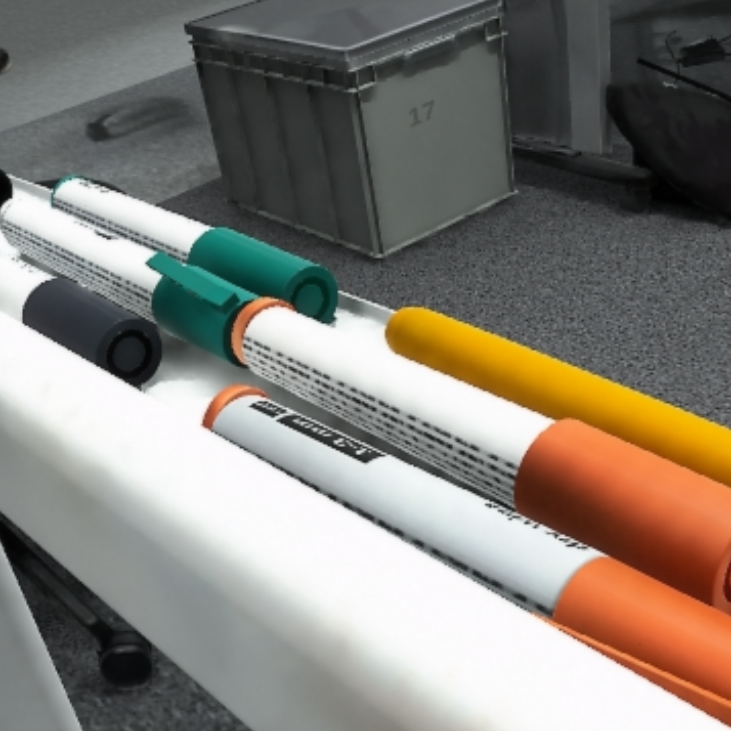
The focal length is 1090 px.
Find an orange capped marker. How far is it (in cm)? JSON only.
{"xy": [459, 416], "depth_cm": 20.5}
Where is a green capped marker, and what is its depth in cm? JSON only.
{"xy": [84, 256], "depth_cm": 31.3}
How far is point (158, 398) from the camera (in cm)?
26.5
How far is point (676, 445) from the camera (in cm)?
19.4
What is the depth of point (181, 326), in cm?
27.5
